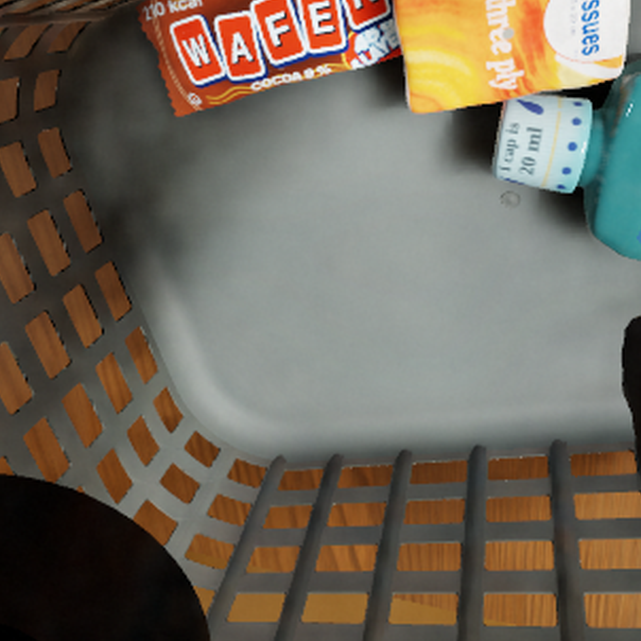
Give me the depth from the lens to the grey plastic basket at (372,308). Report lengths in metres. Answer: 0.326 m.
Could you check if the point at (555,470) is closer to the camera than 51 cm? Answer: Yep.
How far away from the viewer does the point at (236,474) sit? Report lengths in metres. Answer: 0.446 m.
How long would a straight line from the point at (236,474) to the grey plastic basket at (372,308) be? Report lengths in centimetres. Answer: 17.3 cm.
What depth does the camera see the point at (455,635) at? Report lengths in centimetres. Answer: 26.6 cm.
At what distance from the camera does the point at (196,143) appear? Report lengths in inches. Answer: 12.0 in.
